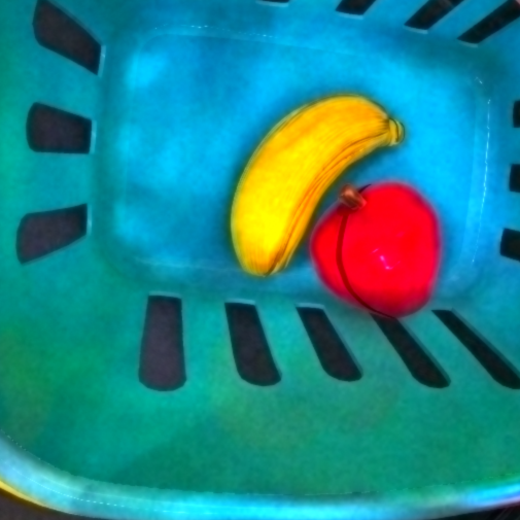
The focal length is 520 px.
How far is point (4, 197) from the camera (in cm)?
12.7
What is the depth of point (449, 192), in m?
0.224
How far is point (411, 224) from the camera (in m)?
0.173
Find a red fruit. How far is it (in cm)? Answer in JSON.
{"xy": [400, 240], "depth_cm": 17.2}
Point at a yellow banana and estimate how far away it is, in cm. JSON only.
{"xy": [261, 211], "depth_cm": 19.2}
